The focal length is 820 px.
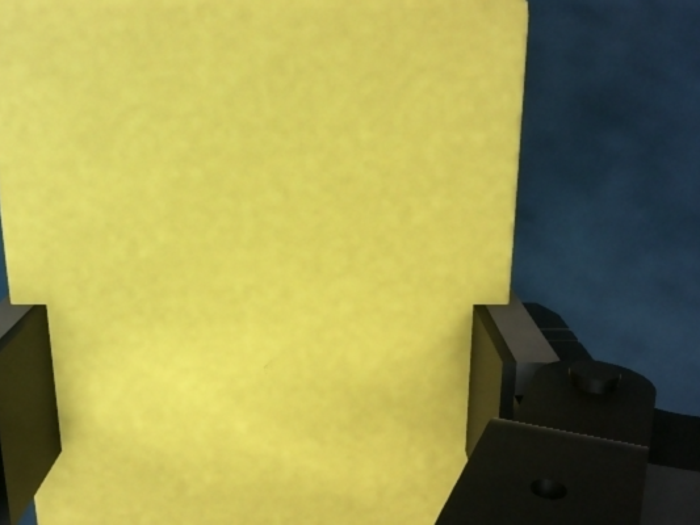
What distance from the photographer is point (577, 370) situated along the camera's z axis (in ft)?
0.275

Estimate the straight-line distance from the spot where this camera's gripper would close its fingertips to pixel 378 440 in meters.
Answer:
0.024

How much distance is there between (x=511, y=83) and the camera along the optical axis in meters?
0.102

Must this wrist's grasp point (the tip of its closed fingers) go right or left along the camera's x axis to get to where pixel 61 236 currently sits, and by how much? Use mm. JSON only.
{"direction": "left", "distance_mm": 25}

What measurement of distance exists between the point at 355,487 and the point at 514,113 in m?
0.057

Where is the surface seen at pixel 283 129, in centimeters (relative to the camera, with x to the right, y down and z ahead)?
(-0.8, -1.7, 10.3)

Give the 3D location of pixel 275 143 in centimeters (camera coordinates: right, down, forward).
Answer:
(-0.9, -1.5, 10.3)

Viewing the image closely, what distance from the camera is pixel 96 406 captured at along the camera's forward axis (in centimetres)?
11.3

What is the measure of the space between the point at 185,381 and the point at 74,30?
4.8 centimetres

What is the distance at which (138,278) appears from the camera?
10.8cm

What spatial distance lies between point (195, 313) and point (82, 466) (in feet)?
0.095

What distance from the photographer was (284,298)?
109 millimetres

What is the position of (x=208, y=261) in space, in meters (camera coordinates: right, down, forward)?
(-0.019, 0.000, 0.107)

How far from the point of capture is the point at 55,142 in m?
0.102

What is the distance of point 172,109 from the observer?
0.101 meters

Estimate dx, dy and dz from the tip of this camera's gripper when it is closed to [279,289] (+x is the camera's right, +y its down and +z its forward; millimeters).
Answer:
(3, -8, -18)

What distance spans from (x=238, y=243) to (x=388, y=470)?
0.129 ft

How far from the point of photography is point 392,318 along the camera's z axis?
110 mm

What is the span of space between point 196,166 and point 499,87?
0.129 feet

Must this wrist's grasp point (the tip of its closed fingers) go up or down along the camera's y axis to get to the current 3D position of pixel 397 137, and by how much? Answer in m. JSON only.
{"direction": "up", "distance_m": 0.027}

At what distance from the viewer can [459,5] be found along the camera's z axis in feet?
0.324
